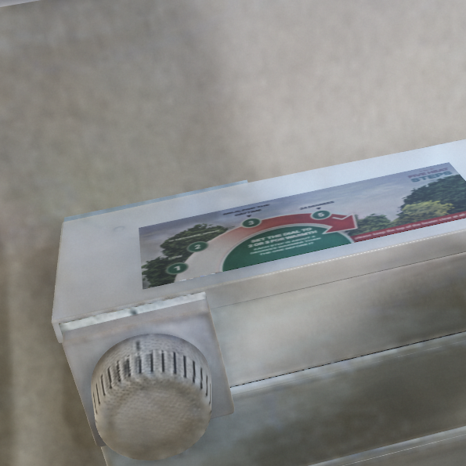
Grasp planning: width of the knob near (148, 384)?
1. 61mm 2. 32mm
1. 61mm

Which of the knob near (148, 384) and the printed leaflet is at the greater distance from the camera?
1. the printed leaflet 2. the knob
1. the printed leaflet

